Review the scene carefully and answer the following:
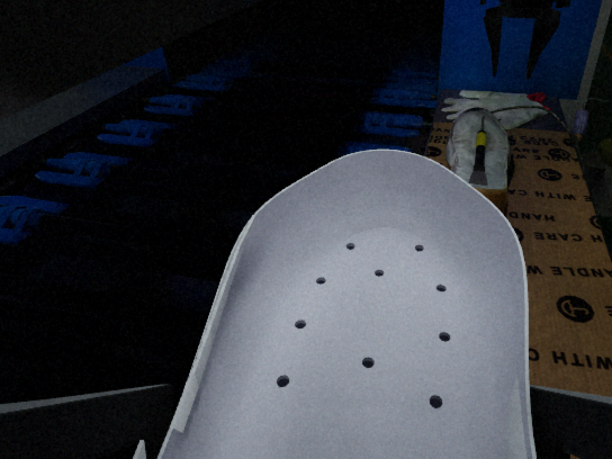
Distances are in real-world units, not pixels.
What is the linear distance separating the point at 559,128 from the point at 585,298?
0.408 m

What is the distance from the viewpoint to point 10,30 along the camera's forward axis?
11.3cm

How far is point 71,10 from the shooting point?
126 millimetres

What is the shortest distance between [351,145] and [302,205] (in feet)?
2.208

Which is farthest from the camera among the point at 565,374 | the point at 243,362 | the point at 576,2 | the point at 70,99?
the point at 70,99

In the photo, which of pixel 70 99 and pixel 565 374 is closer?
pixel 565 374

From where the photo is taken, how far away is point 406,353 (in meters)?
0.120

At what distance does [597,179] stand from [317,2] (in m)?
1.013

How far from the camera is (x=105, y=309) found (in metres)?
0.550

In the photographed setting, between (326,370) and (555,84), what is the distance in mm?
898

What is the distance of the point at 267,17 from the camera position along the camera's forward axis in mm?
1450

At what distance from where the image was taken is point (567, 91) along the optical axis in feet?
2.605

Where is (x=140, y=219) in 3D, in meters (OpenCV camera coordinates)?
(-0.232, -0.020, 0.682)

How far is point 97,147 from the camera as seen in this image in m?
1.009

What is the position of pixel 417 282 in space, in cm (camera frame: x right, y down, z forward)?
(3.7, 1.6, 14.2)

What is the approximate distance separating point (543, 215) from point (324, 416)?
0.515 metres

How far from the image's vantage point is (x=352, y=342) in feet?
0.410

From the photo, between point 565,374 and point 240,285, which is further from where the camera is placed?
point 565,374

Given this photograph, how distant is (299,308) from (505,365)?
0.059m

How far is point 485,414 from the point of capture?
4.12 inches

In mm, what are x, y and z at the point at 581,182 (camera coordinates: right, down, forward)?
(390, -66, 571)

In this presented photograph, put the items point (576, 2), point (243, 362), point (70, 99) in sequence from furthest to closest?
point (70, 99), point (576, 2), point (243, 362)
